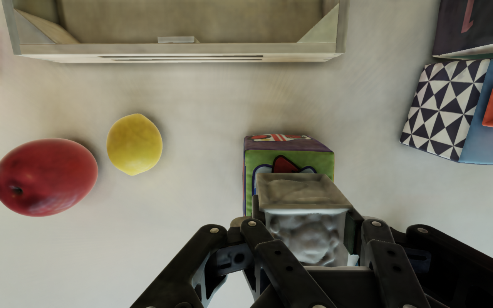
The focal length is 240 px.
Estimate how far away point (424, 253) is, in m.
0.107
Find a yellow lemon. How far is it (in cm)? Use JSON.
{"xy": [124, 149], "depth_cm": 22.3}
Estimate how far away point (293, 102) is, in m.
0.264
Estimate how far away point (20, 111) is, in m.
0.268
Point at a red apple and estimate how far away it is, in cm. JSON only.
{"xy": [34, 188], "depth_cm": 20.9}
